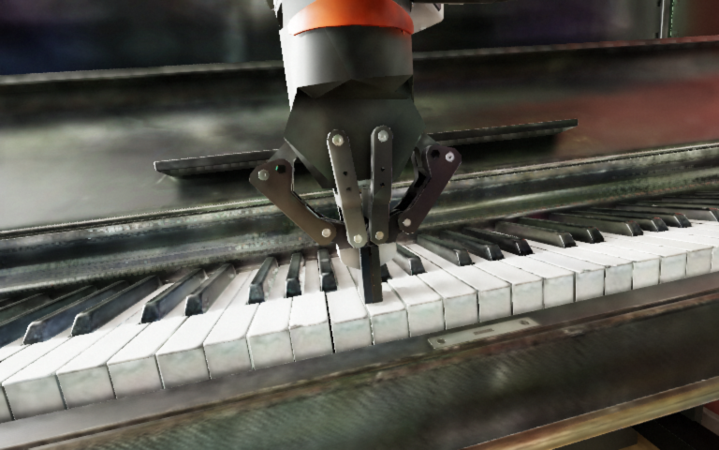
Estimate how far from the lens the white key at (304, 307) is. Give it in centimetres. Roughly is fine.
19
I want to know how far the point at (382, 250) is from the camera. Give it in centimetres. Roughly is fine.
18
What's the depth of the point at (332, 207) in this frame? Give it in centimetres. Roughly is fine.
31
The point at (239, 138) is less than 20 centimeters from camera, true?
no
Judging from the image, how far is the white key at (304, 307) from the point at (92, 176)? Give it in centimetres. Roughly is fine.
28
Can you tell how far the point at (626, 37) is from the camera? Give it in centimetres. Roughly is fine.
51
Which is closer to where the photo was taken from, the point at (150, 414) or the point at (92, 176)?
point at (150, 414)
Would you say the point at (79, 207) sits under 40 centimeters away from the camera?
yes
